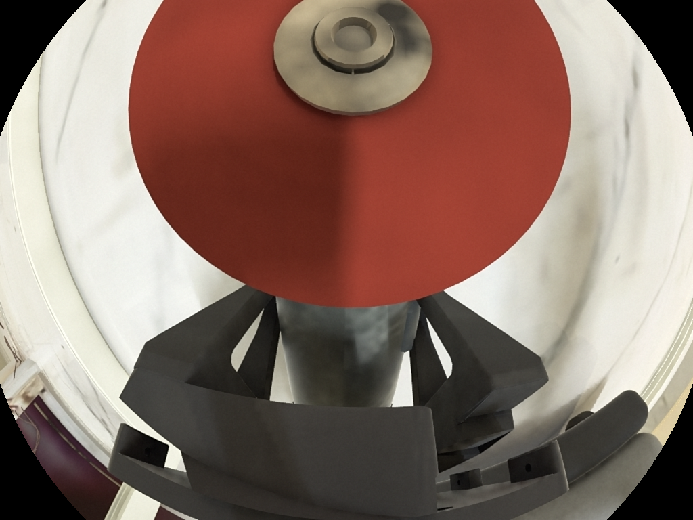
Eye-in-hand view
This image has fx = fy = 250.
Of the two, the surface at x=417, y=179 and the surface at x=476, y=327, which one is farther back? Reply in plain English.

The surface at x=476, y=327 is deeper.

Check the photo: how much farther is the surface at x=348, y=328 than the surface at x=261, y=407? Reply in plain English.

0.043m.

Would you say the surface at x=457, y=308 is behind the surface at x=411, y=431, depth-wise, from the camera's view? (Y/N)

Y

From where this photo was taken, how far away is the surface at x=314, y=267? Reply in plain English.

Somewhere near 0.047m.

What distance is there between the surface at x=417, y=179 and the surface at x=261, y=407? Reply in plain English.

About 0.050m, straight-line.

